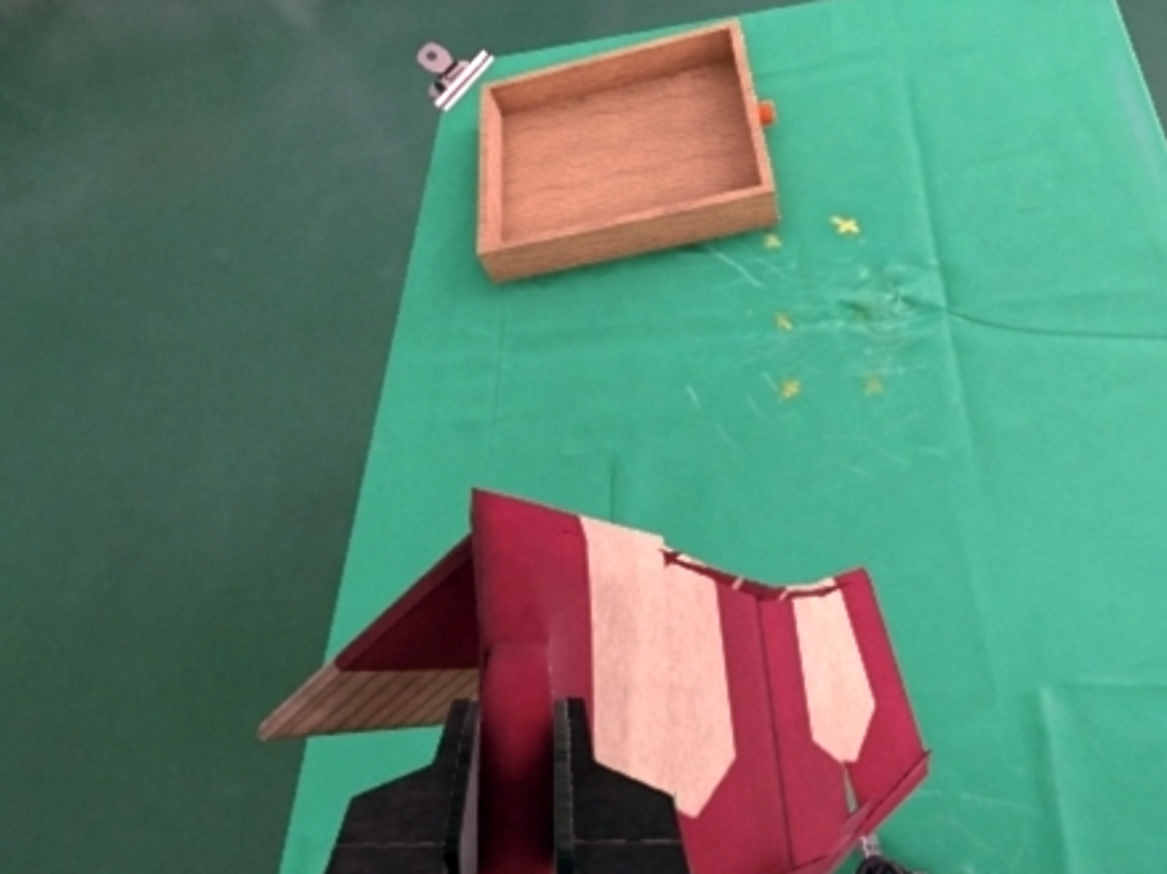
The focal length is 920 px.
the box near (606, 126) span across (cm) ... 24.8
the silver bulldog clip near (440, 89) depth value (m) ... 0.945
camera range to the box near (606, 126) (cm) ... 82.6
